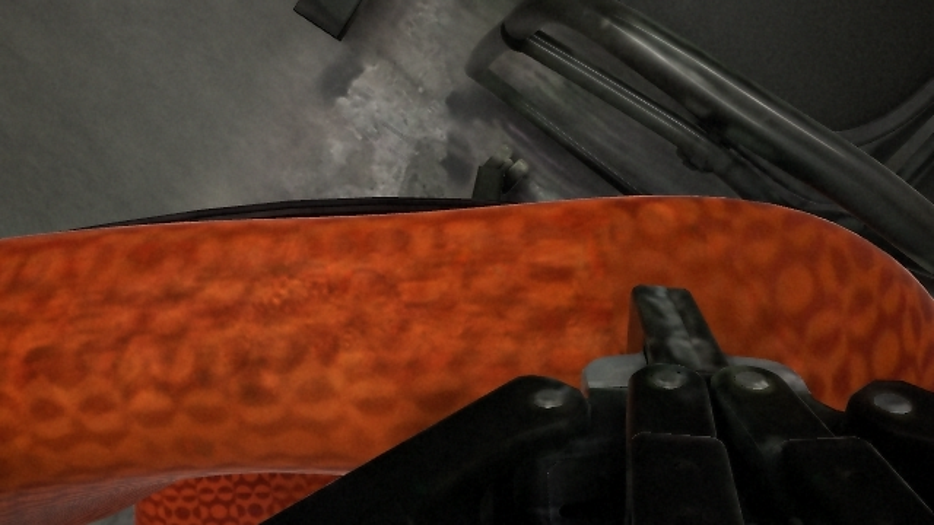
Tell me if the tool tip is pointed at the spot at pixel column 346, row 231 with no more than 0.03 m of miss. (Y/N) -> N
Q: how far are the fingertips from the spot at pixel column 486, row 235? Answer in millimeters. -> Distance is 72 mm.
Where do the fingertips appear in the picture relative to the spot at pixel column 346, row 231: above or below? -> The fingertips appear below the spot at pixel column 346, row 231 in the picture.
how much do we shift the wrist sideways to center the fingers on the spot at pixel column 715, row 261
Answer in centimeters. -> 2.7 cm to the right or so.
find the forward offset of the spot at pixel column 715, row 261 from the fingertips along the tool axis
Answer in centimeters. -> 6.1 cm more.
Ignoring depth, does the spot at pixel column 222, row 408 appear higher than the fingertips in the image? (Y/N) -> N.
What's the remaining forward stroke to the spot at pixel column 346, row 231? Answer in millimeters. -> 64 mm ahead.
